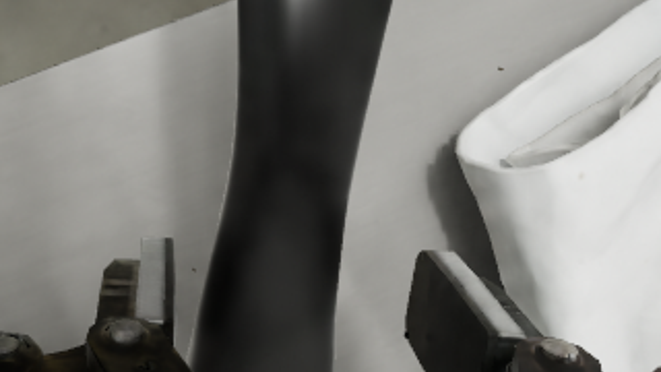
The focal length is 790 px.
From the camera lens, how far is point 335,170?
148 mm

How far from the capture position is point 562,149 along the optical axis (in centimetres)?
22.1

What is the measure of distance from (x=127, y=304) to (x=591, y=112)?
159 mm

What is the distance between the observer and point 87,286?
0.215 meters

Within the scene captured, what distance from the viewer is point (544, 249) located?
21.4 centimetres

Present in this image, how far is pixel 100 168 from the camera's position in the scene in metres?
0.212

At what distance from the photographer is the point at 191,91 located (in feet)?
0.713

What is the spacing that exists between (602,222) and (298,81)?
0.344 feet

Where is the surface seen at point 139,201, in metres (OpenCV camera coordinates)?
(-0.054, 0.004, 0.217)

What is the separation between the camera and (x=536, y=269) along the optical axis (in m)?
0.218

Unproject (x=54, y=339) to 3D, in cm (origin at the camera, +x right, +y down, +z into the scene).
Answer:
(-7.8, 4.4, 21.4)

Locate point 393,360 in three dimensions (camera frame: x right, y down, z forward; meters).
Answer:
(0.017, 0.053, 0.249)

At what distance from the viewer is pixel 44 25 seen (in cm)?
105.1

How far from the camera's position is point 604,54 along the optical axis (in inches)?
9.88
